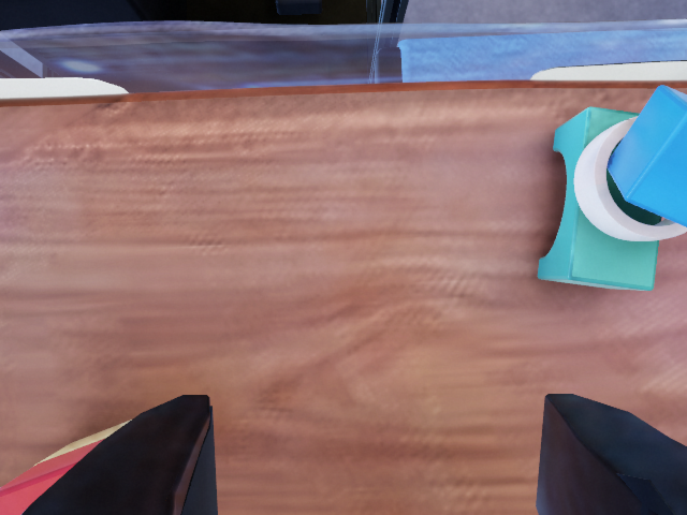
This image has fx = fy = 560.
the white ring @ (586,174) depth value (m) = 0.18
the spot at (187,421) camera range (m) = 0.08
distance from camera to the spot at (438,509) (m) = 0.22
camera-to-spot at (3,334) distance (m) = 0.22
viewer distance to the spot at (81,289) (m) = 0.22
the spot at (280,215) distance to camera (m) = 0.22
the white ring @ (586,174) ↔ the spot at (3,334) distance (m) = 0.22
